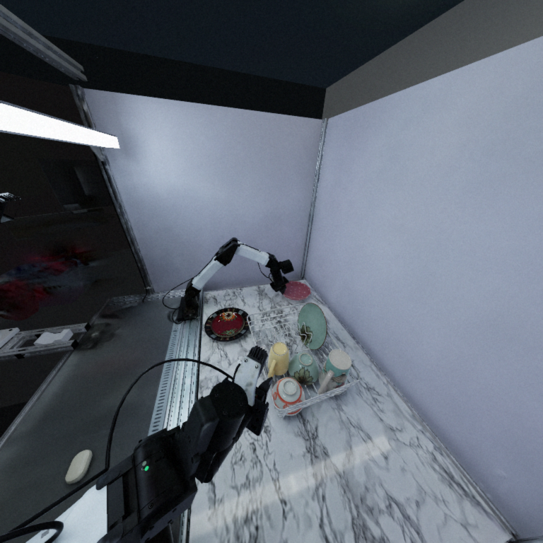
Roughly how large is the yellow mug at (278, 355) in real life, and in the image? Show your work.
Physical size ≈ 12.4 cm
Edge pixels: (278, 341), (278, 375)
Apparent size = 375 − 341 = 34 px
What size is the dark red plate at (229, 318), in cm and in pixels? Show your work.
Physical size ≈ 16.4 cm
Edge pixels: (210, 323), (243, 323)
Apparent size = 243 − 210 = 33 px
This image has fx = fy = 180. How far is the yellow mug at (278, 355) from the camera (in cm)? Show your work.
Distance = focal length × physical size ÷ apparent size = 180 × 12.4 ÷ 34 = 65.6 cm
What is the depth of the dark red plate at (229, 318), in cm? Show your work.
Distance = focal length × physical size ÷ apparent size = 180 × 16.4 ÷ 33 = 89.5 cm
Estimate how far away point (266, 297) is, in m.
1.14
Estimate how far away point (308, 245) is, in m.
1.27
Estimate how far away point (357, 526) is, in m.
0.42
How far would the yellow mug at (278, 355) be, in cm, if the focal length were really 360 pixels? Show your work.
Distance = focal length × physical size ÷ apparent size = 360 × 12.4 ÷ 34 = 131.3 cm
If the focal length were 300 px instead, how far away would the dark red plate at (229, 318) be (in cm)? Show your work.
Distance = focal length × physical size ÷ apparent size = 300 × 16.4 ÷ 33 = 149.1 cm
